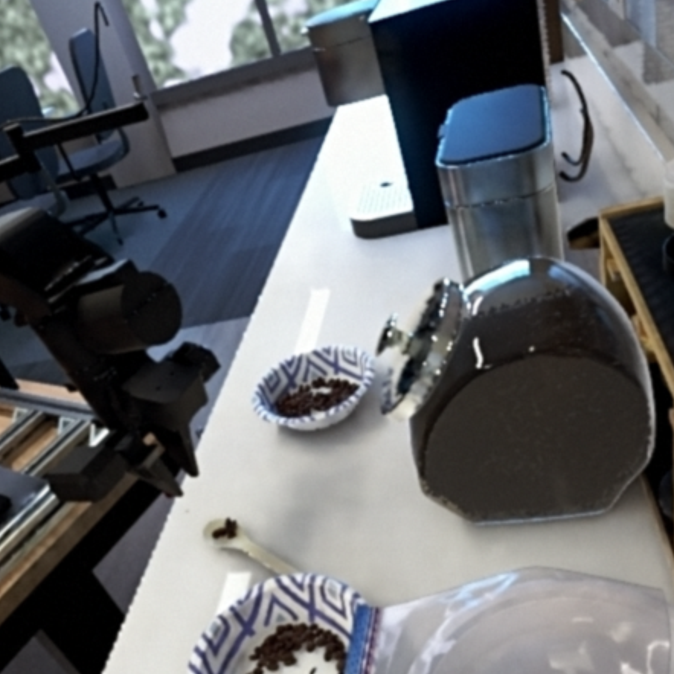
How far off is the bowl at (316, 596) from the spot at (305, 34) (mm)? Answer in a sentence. A string stretched from the spot at (305, 34) to the bowl at (316, 596) would measure 895 millimetres.
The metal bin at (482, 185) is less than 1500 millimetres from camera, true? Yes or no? yes
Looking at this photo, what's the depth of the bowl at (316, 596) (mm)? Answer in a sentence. From the viewpoint of this photo, the bowl at (316, 596) is 570 millimetres away.
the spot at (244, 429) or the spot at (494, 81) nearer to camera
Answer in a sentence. Weighing the spot at (244, 429) against the spot at (494, 81) for camera distance, the nearer is the spot at (244, 429).
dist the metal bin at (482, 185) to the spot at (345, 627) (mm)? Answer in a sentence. The straight-line distance between the metal bin at (482, 185) and the spot at (345, 627) is 478 millimetres.
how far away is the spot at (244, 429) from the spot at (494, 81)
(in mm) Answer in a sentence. As the crow flies, the spot at (494, 81) to the spot at (244, 429) is 616 millimetres.
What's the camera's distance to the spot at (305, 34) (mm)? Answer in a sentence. The spot at (305, 34) has a depth from the camera of 1138 millimetres.
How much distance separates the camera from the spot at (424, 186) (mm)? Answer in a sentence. In camera coordinates, the spot at (424, 186) has a depth of 1136 millimetres.
